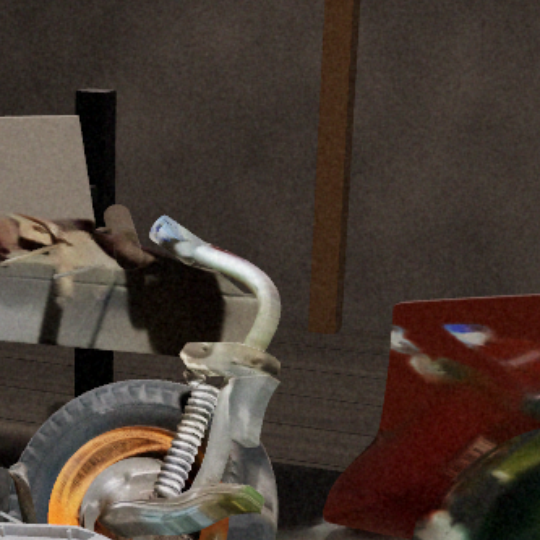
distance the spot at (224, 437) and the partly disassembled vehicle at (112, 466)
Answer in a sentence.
The direct distance between the spot at (224, 437) and the partly disassembled vehicle at (112, 466) works out to 0.6 ft.
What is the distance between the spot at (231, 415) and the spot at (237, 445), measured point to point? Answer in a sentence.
In the real scene, the spot at (231, 415) and the spot at (237, 445) are separated by 0.2 ft, point to point.
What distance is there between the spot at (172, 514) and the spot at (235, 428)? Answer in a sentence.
The straight-line distance between the spot at (172, 514) and the spot at (235, 428) is 0.5 ft.
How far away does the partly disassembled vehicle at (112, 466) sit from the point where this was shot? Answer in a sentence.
The z-distance from the camera to the partly disassembled vehicle at (112, 466) is 6.4 ft.
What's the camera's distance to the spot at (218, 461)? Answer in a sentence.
Relative to the camera, the spot at (218, 461) sits at a depth of 6.1 ft.
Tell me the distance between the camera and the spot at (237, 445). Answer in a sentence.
In this image, the depth of the spot at (237, 445) is roughly 6.3 ft.
